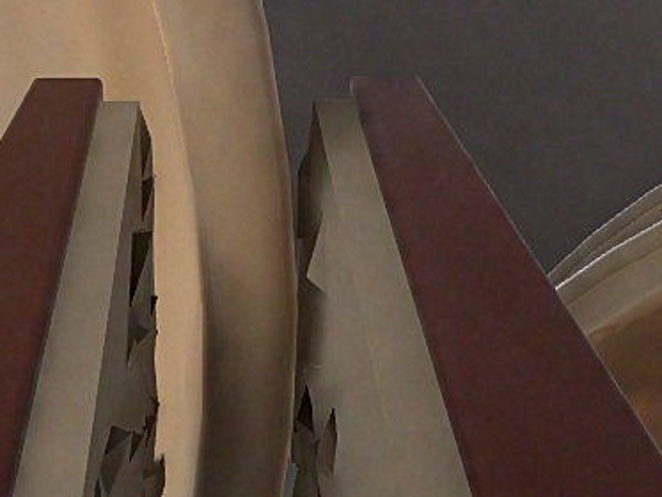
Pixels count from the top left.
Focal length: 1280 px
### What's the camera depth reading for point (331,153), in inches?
2.3 in

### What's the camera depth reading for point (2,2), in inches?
4.1 in

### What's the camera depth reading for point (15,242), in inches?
1.9 in

